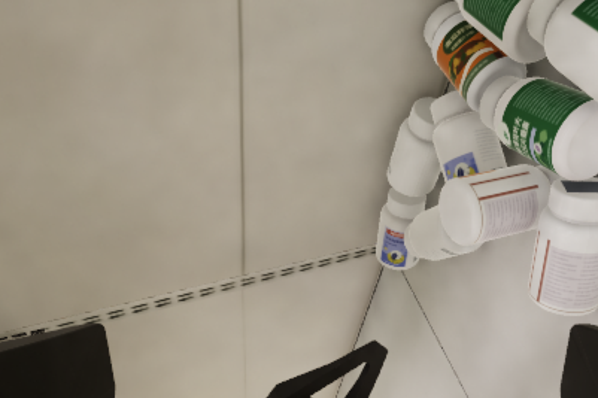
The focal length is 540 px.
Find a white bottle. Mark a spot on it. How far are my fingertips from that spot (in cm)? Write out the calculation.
Where the fingertips would meet: pixel (337, 359), depth ≈ 9.1 cm
White bottle: pixel (518, 203), depth ≈ 35.4 cm
Forward = object depth - fingertip depth = 35.4 - 9.1 = 26.3 cm
Right of the fingertips ≈ 11.9 cm
Down from the fingertips ≈ -4.9 cm
Total distance = √(forward² + right² + down²) = √(26.3² + 11.9² + (-4.9)²) = 29.3 cm
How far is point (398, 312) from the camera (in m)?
0.705
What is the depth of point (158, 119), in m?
0.404
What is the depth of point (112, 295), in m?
0.556
